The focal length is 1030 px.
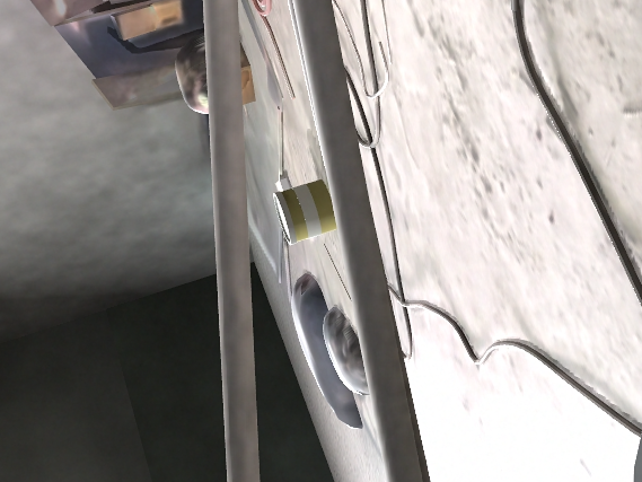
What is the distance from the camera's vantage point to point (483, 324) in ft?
6.513

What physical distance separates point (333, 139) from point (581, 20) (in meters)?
1.119

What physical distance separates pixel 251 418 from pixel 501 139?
1454mm

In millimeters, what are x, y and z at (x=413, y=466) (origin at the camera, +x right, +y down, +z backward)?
(12, 30, -137)

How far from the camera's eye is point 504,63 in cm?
145.3

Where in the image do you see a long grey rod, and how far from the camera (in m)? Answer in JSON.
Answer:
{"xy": [319, 38], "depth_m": 0.127}

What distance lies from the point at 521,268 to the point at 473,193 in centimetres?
18.9

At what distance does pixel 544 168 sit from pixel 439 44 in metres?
0.377

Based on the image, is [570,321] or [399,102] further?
[399,102]

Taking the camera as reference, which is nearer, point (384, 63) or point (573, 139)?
point (573, 139)

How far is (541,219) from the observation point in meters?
1.507

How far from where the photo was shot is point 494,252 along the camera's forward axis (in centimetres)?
177.2

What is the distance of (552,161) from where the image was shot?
1397 mm

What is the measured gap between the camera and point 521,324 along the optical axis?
1.751 metres

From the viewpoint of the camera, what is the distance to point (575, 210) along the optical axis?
53.92 inches

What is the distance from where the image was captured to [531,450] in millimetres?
1932

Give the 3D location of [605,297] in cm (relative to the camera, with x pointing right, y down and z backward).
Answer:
(37.7, 7.5, -136.5)

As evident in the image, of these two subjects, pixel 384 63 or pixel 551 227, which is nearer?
pixel 551 227
